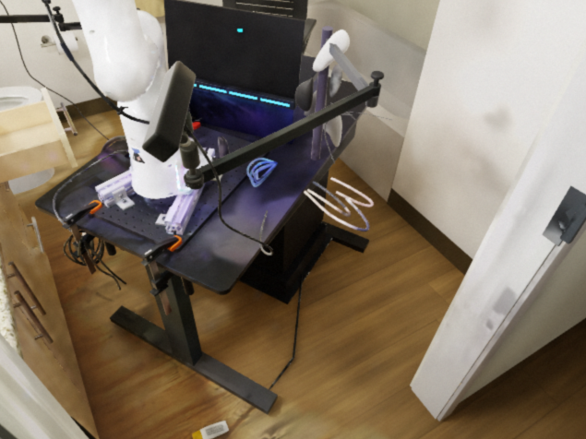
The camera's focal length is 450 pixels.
(1) Looking at this photo, what's the depth of the drawer seen at <37, 132>? (in meters)
Solution: Maybe 1.41 metres.
(2) Looking at this photo, what's the depth of the tube seen at <206, 434>? (in meters)
Solution: Maybe 1.41 metres.
(3) Looking at this photo, what's the depth of point <340, 96>? (in meters)
Solution: Maybe 1.58 metres.
(4) Looking at this photo, what's the depth of point <388, 377>? (in meters)
Solution: Maybe 1.60 metres.
(5) Looking at this photo, what's the depth of point <551, 12>? (in meters)
Solution: Maybe 1.28 metres.
